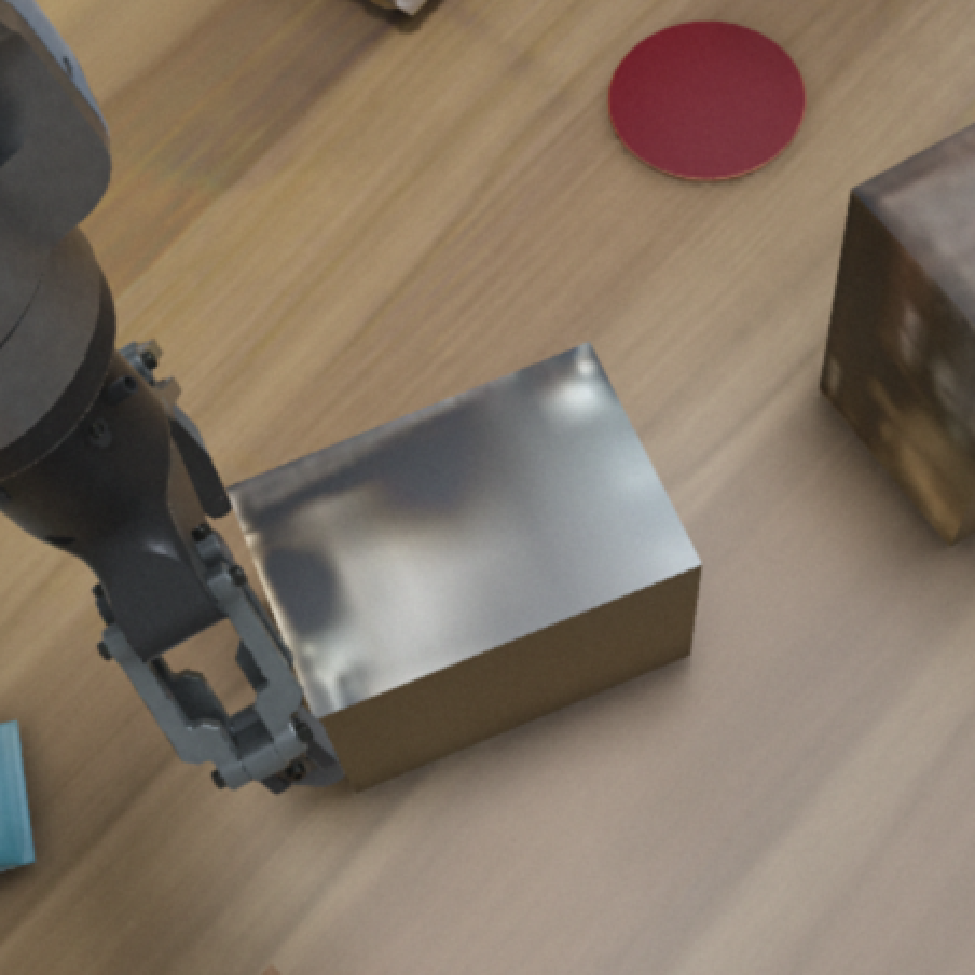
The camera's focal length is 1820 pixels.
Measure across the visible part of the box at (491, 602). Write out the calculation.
Physical size ≈ 12.8 cm
Edge pixels: (415, 412), (538, 717)
Size in the image = sqrt((538 - 415)^2 + (717 - 412)^2) = 329 px
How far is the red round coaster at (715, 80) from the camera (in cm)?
80.0
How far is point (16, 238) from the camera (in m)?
0.371
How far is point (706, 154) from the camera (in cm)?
80.3
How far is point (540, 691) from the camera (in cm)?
67.5
